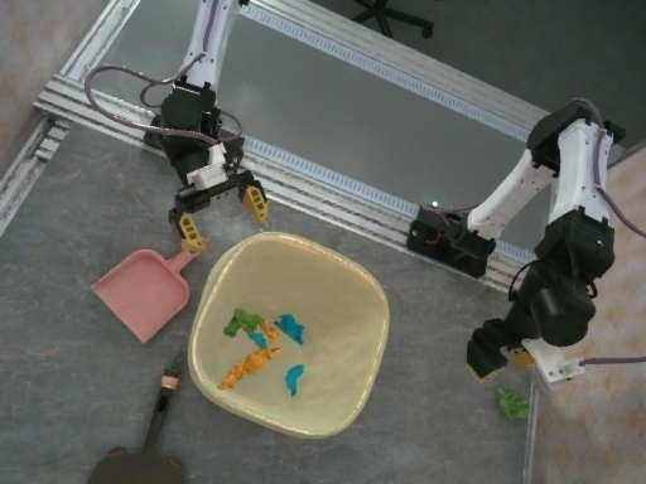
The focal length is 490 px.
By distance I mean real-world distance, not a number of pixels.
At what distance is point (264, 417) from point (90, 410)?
385 mm

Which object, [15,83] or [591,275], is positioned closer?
[591,275]

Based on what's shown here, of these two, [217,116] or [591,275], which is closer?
[591,275]

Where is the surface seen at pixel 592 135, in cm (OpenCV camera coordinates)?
(40.4, -16.0, 73.8)

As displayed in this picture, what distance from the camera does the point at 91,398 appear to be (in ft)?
2.720

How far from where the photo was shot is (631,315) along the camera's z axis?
0.969 metres

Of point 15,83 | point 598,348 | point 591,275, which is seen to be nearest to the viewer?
point 591,275

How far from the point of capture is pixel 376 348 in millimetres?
694

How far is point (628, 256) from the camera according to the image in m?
1.033

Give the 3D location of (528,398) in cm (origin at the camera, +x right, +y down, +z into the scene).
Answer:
(44.2, 33.8, 106.1)

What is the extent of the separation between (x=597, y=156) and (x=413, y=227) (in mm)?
462

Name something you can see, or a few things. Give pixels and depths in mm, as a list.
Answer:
- pink dustpan (152, 304): 909 mm
- green paper scrap (516, 406): 1021 mm
- large blue paper scrap (289, 329): 915 mm
- dark brown brush (114, 465): 788 mm

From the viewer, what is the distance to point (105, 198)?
959 mm

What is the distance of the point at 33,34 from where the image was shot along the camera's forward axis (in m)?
0.902

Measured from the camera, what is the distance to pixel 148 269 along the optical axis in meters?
0.930

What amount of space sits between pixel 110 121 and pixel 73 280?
0.347 m

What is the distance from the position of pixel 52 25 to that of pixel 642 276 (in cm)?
125.6

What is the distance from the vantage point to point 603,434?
0.928 metres
